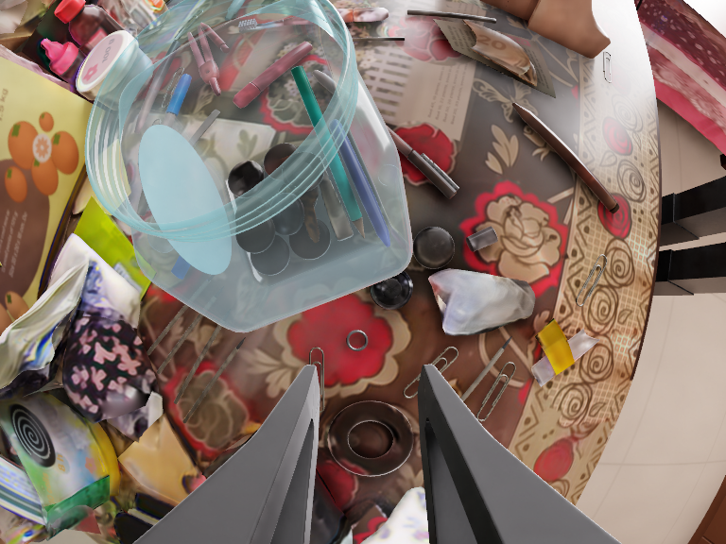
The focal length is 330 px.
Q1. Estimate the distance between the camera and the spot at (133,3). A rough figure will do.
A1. 19 cm

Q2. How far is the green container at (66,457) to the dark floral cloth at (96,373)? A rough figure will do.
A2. 9 cm

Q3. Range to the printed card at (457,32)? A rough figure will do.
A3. 21 cm

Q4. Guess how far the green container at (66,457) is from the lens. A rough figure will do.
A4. 15 cm

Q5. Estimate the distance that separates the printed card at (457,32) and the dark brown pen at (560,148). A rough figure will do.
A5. 12 cm

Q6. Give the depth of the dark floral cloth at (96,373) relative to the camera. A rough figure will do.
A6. 18 cm

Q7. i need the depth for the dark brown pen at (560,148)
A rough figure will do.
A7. 20 cm

